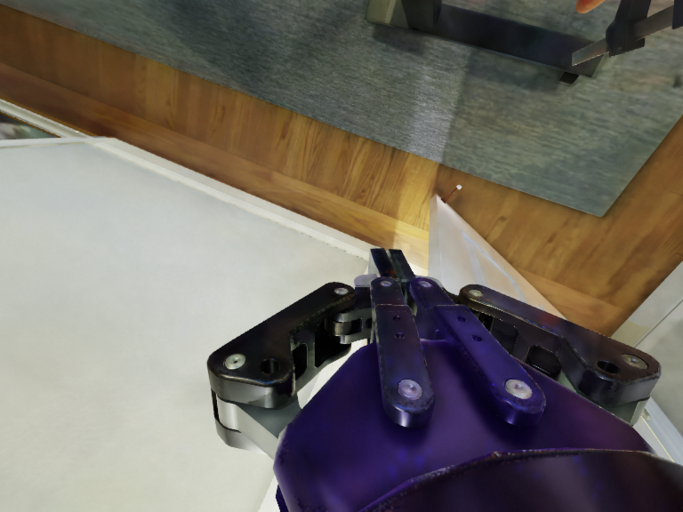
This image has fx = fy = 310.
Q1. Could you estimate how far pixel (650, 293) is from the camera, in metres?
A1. The camera is 1.115m from pixel (650, 293).

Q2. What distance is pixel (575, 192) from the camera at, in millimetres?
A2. 1049mm.

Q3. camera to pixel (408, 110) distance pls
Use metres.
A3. The camera is 1.084m from pixel (408, 110).

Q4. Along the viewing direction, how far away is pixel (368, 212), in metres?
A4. Pixel (368, 212) sits about 1.267m away.

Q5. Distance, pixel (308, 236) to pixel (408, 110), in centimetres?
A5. Around 57.3cm, point to point.

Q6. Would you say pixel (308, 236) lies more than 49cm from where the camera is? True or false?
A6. true

